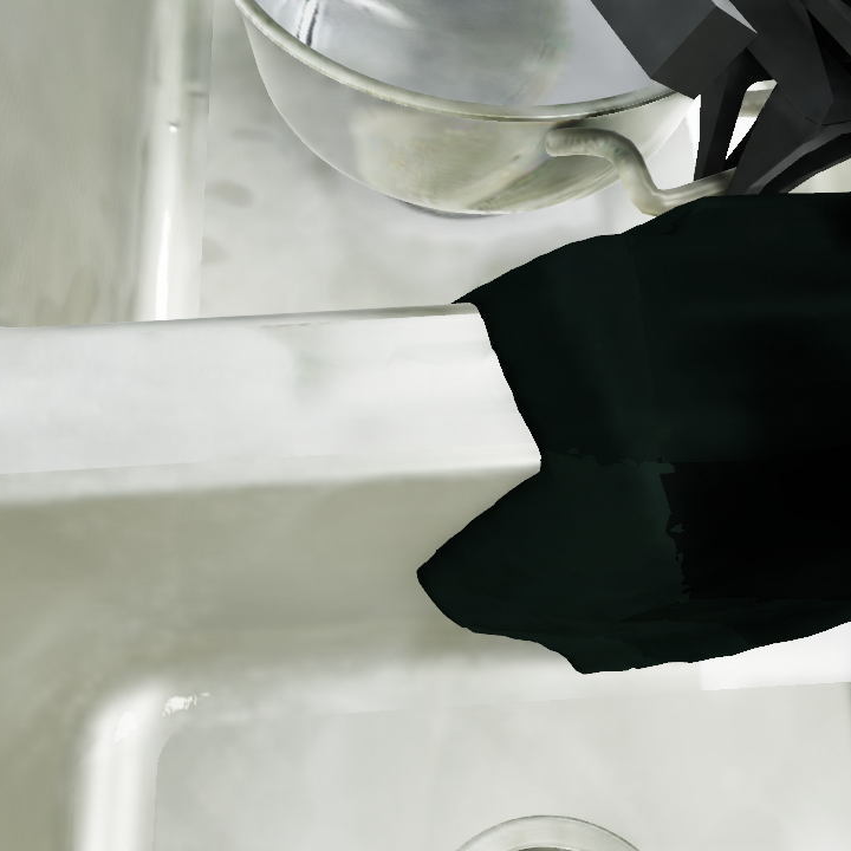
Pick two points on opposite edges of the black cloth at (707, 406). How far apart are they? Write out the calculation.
True size ≈ 11.8 cm
Edges: (644, 222), (789, 641)
Size in the image = sqrt((789 - 644)^2 + (641 - 222)^2) = 443 px
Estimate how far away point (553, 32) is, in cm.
47.8
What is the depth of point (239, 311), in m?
0.420
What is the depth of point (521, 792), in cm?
32.1
